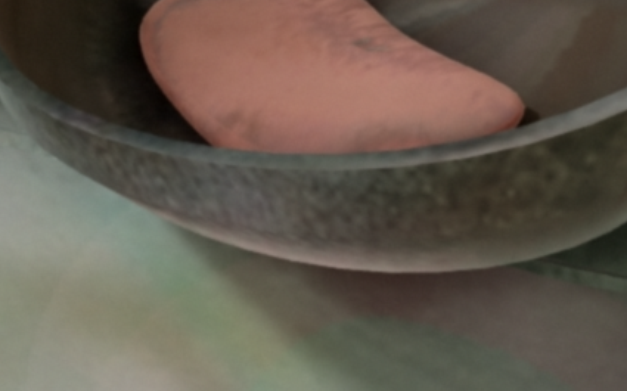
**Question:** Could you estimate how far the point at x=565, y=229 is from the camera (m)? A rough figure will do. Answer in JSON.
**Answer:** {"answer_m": 0.38}

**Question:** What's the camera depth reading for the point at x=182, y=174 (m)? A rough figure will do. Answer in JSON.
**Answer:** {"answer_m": 0.38}

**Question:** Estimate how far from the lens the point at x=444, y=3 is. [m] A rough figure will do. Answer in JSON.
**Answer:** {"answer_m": 0.42}

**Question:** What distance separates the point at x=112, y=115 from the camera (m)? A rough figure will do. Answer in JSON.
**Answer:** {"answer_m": 0.41}

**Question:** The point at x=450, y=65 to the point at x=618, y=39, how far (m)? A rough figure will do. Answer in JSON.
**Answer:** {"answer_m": 0.02}

